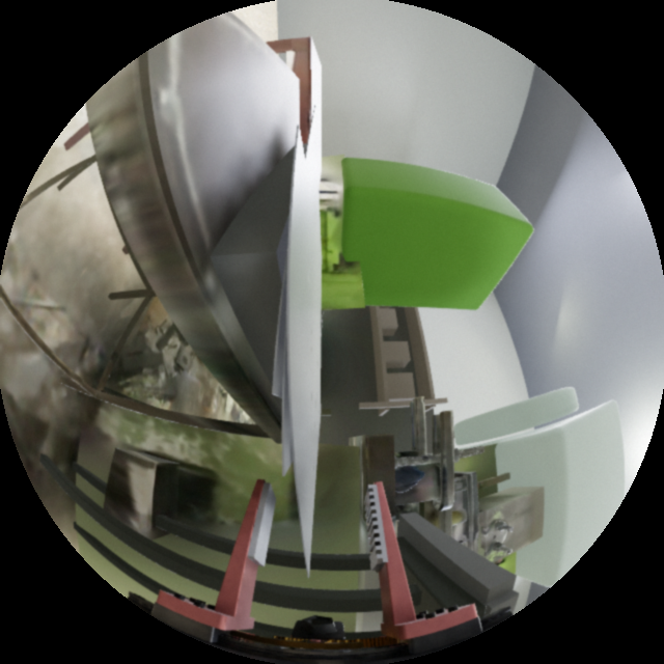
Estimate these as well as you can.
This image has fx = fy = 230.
Prompt: What left-right shift would put the TCP in line with the spot at pixel column 261, row 363 (meters)? Answer in a sentence.
Response: The side-to-side move that centers the gripper on the spot at pixel column 261, row 363 is 0.041 metres to the left.

Prompt: What left-right shift would put the TCP in line with the grey metal plate near column 288, row 316 (meters)? Answer in a sentence.
Response: The side-to-side move that centers the gripper on the grey metal plate near column 288, row 316 is 0.008 metres to the left.

Prompt: What left-right shift would put the TCP in line with the spot at pixel column 232, row 256 (meters)? Answer in a sentence.
Response: The side-to-side move that centers the gripper on the spot at pixel column 232, row 256 is 0.031 metres to the left.

Prompt: What left-right shift would put the TCP in line with the spot at pixel column 270, row 220 (meters)? Answer in a sentence.
Response: The side-to-side move that centers the gripper on the spot at pixel column 270, row 220 is 0.021 metres to the left.

Prompt: Would the hand remain short of the grey metal plate near column 288, row 316 following a 0.02 metres forward move along its axis?
Response: no

Prompt: If we only count the gripper's forward direction, how far is the spot at pixel column 270, row 220 from the fingertips (meters)? Answer in a sentence.
Response: To be level with the spot at pixel column 270, row 220, the gripper must still advance 0.044 metres.

